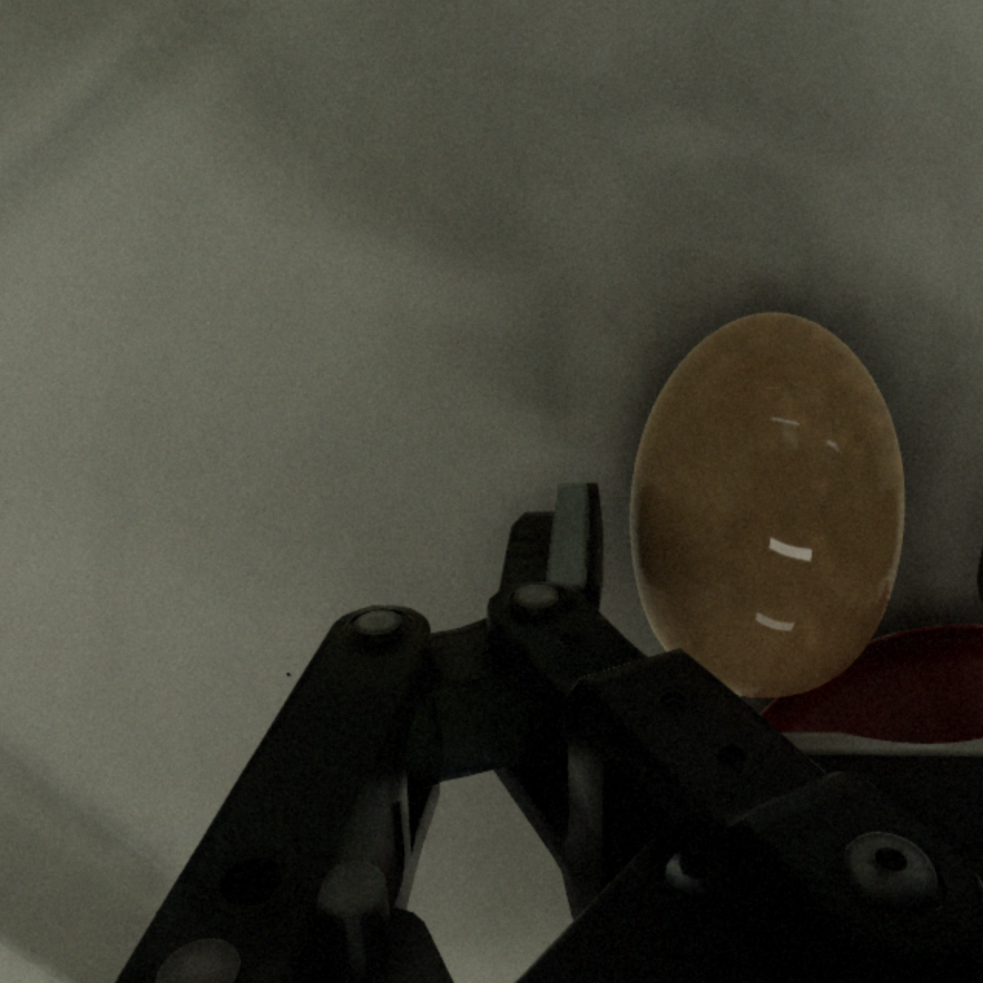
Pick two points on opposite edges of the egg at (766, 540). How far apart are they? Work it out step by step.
True size ≈ 6.0 cm
Edge pixels: (766, 313), (766, 697)
Apparent size = 697 - 313 = 384 px
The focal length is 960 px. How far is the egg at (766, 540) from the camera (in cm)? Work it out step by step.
Depth = focal length · true size / apparent size = 960 · 6.0 / 384 = 15.0 cm
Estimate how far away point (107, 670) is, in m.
0.198
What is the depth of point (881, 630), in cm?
19.6
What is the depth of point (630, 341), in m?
0.170
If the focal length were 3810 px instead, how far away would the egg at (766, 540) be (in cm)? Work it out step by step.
Depth = focal length · true size / apparent size = 3810 · 6.0 / 384 = 59.5 cm
